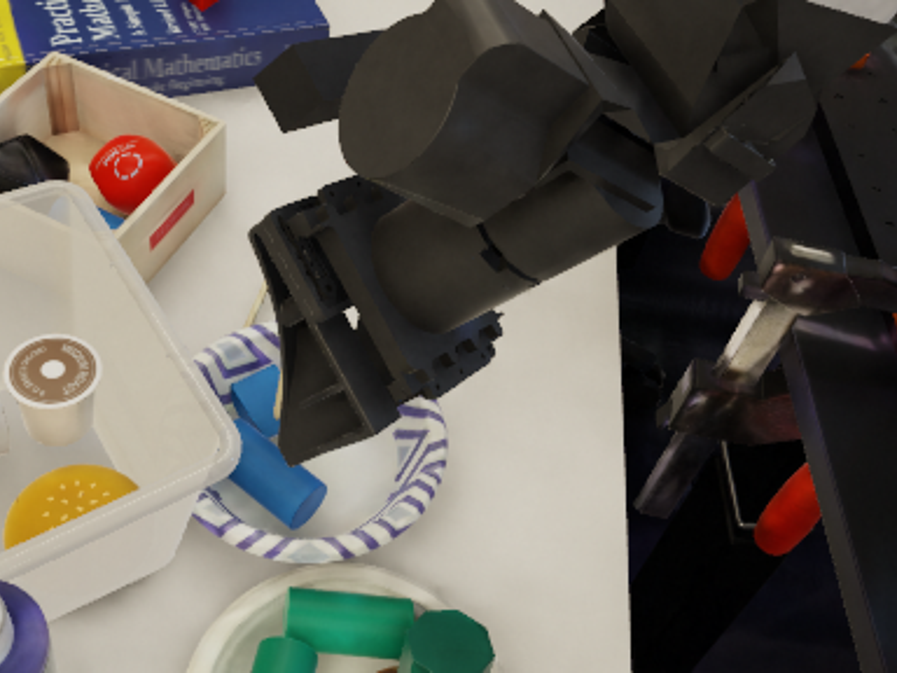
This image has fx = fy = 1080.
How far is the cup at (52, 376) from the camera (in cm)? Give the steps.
Physical size ~ 6.0 cm
Edges: (52, 334), (52, 446)
Size in pixels = 446 - 334 = 112 px
Distance from the camera = focal length * physical size / size in pixels = 1080 * 6.0 / 112 = 57.9 cm
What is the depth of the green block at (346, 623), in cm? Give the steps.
Physical size ~ 2.9 cm
Edges: (344, 656), (350, 591)
Size in pixels = sqrt((350 - 344)**2 + (656 - 591)**2) = 65 px
Distance from the camera = focal length * physical size / size in pixels = 1080 * 2.9 / 65 = 48.2 cm
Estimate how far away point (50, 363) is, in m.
0.562
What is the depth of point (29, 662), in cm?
36.8
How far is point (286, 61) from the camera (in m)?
0.414
